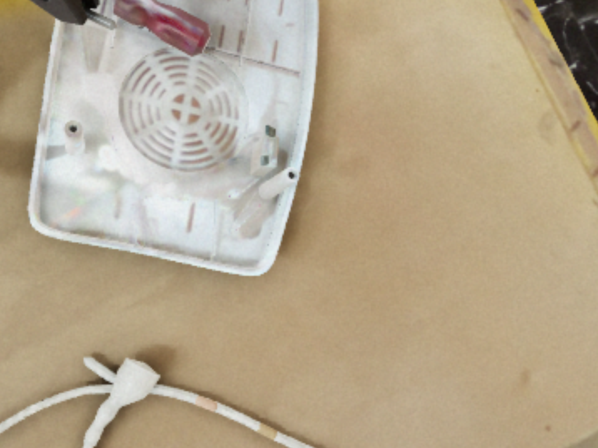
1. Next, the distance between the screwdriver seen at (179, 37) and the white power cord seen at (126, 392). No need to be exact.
About 18 centimetres
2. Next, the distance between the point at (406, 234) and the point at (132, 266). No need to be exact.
About 17 centimetres
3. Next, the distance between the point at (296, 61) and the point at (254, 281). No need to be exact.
About 13 centimetres
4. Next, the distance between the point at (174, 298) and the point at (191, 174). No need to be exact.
About 7 centimetres
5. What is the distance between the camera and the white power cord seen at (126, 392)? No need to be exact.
About 26 centimetres
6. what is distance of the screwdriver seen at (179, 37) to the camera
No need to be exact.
About 27 centimetres
